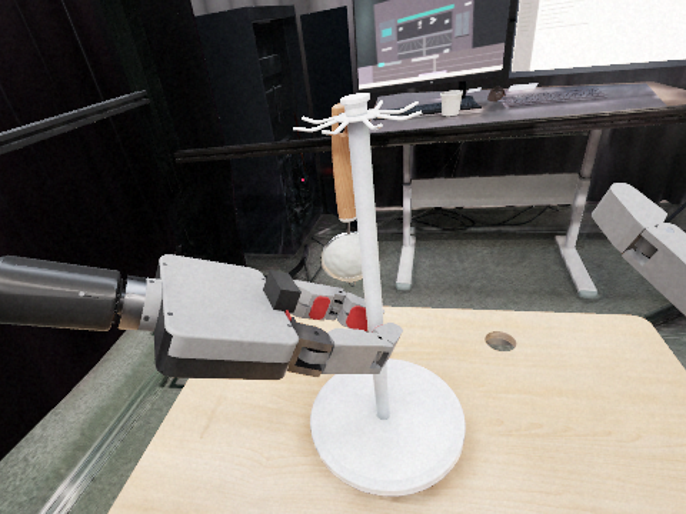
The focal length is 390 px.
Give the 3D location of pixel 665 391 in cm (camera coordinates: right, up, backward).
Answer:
(46.2, -19.6, -61.1)

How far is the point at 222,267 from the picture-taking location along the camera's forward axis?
1.338 ft

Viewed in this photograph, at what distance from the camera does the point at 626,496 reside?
493 millimetres

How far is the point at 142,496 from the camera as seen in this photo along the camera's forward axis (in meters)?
0.514

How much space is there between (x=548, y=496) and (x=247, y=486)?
378 mm

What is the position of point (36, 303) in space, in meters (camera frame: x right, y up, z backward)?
(-0.226, -0.034, -0.264)

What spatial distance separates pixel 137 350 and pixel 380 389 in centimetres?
151.4

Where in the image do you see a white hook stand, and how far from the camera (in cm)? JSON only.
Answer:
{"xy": [402, 434], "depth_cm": 51.7}

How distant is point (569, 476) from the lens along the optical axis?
0.515m

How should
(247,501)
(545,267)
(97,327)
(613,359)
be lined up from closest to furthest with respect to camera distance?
(97,327) → (247,501) → (613,359) → (545,267)

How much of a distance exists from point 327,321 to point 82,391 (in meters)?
1.288

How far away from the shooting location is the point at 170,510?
497mm

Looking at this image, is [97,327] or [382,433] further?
[382,433]

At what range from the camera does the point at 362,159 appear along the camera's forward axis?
351 mm

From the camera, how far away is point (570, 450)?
54.3cm

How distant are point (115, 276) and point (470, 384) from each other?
1.803ft

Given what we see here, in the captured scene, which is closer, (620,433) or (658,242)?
(658,242)

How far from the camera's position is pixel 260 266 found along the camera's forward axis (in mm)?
2159
